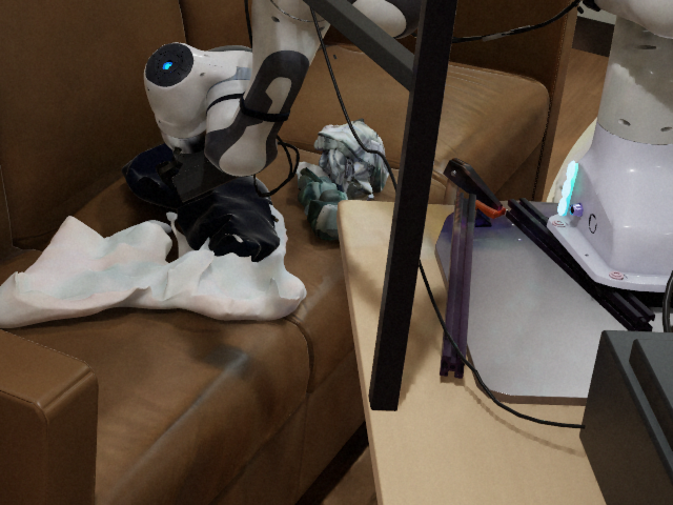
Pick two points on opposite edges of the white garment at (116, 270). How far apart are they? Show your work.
True size: about 40.8 cm
Endpoints: (9, 277), (283, 261)
Size in pixels = sqrt((283 - 9)^2 + (277 - 261)^2) = 274 px
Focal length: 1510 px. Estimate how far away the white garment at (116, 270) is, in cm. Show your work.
Distance = focal length * true size / size in pixels = 1510 * 40.8 / 274 = 224.8 cm
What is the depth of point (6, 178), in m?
2.39
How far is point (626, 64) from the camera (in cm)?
173.8
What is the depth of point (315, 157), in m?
2.77
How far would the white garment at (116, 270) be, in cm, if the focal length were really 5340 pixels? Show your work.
Distance = focal length * true size / size in pixels = 5340 * 40.8 / 274 = 795.2 cm
